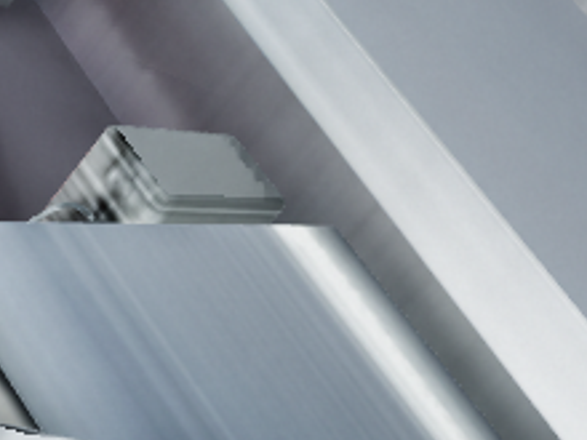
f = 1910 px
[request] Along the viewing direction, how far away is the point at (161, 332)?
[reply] In this image, the depth of the point at (161, 332) is roughly 26.6 inches.
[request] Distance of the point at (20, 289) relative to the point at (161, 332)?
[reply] Taking depth into account, the point at (161, 332) and the point at (20, 289) are 2.3 inches apart.
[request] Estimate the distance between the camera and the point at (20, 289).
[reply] The point at (20, 289) appears at a camera distance of 25.3 inches.
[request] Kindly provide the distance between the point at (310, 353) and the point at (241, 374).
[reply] The distance from the point at (310, 353) to the point at (241, 374) is 1.9 inches.
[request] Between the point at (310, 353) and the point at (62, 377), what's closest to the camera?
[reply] Between the point at (310, 353) and the point at (62, 377), the one that comes first in depth is the point at (62, 377).
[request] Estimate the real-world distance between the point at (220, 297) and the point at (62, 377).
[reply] The segment joining the point at (220, 297) and the point at (62, 377) has a length of 4.4 inches.
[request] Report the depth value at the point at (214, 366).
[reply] The distance between the lens and the point at (214, 366) is 26.8 inches.
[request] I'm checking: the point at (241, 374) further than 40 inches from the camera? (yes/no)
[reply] No.
